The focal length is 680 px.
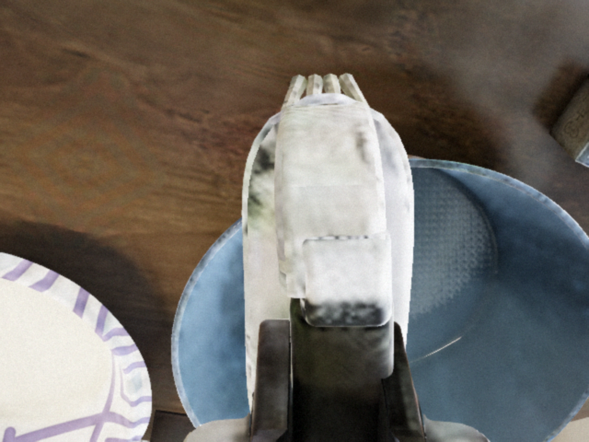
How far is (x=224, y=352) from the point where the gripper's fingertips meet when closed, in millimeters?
161

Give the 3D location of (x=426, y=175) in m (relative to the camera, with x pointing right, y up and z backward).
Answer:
(0.059, 0.020, -0.304)

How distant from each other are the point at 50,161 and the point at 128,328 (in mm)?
94

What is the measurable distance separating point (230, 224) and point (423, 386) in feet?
0.424

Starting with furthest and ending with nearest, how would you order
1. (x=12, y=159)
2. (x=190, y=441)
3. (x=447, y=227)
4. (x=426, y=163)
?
(x=447, y=227) > (x=12, y=159) > (x=426, y=163) > (x=190, y=441)

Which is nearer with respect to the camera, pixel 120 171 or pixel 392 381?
pixel 392 381

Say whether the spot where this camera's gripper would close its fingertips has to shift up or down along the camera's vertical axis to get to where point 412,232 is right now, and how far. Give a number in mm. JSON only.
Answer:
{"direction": "up", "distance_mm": 27}

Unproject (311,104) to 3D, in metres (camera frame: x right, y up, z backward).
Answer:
(0.004, 0.025, -0.145)

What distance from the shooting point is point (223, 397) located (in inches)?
11.90

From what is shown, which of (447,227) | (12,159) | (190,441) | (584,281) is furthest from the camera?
(447,227)

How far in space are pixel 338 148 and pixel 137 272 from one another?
0.221 meters

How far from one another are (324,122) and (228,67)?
0.515 feet

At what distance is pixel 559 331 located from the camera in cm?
29.6

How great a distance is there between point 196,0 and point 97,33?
42 millimetres

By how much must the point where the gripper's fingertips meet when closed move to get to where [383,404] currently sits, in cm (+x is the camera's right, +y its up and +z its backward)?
(0.9, -0.5, 2.6)

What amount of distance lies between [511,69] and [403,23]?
0.050 metres

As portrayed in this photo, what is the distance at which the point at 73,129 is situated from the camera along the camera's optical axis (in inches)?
11.39

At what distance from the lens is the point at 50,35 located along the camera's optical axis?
27.0 cm

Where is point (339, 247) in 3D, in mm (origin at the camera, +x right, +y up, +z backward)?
(8, -5, -118)

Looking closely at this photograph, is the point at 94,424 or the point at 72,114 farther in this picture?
the point at 94,424

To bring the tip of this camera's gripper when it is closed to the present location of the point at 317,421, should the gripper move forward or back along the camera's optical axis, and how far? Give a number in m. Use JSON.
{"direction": "back", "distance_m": 0.019}

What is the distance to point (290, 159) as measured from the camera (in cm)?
12.2

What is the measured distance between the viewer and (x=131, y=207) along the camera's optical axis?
12.15 inches

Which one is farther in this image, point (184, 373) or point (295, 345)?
point (184, 373)

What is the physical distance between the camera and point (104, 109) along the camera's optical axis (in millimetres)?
286

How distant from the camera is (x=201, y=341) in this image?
28.7 centimetres

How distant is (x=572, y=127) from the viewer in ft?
0.926
